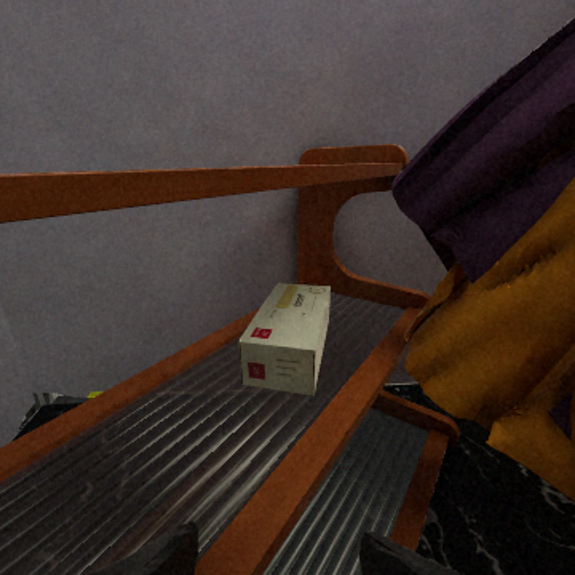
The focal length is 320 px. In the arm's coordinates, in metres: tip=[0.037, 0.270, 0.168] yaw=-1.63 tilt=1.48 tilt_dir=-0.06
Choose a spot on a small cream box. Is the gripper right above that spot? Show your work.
Small cream box: at (278, 353)
Spot straight below the gripper: below the picture
Error right in the picture: about 0.002 m
Error up in the picture: about 0.103 m
Picture right, in the arm's axes = (cos(yaw), sin(yaw)) = (cos(-1.63), sin(-1.63)) = (-0.059, -0.998)
Picture up, in the arm's axes = (-sin(yaw), cos(yaw)) = (0.998, -0.059)
Move = error right * picture right + error up * picture up = 0.002 * (-0.059, -0.998) + 0.103 * (0.998, -0.059) = (0.103, -0.008) m
Goal = tip + move = (0.037, 0.270) + (0.103, -0.008) = (0.140, 0.262) m
Distance to move = sqrt(0.103^2 + (-0.008)^2) = 0.103 m
Lined up (within 0.02 m)? 0.103 >= 0.02, so no
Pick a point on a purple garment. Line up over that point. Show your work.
Purple garment: at (467, 221)
Spot straight below the gripper: below the picture
Error right in the picture: about 0.123 m
Error up in the picture: about 0.136 m
Picture right, in the arm's axes = (cos(yaw), sin(yaw)) = (cos(-1.63), sin(-1.63)) = (-0.059, -0.998)
Picture up, in the arm's axes = (-sin(yaw), cos(yaw)) = (0.998, -0.059)
Move = error right * picture right + error up * picture up = 0.123 * (-0.059, -0.998) + 0.136 * (0.998, -0.059) = (0.128, -0.131) m
Goal = tip + move = (0.037, 0.270) + (0.128, -0.131) = (0.165, 0.139) m
Distance to move = sqrt(0.128^2 + (-0.131)^2) = 0.183 m
Lined up before the move (within 0.02 m)? 0.183 >= 0.02, so no
